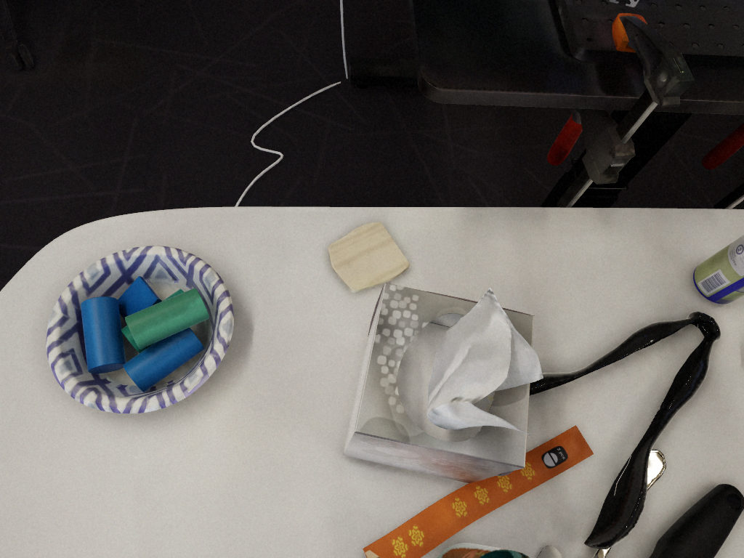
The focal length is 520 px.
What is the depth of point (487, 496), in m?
0.440
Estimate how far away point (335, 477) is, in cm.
43.9
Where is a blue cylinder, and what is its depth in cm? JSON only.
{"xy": [160, 362], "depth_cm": 43.3}
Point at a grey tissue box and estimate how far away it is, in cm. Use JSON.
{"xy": [479, 357], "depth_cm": 31.4}
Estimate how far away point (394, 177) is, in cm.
149.5
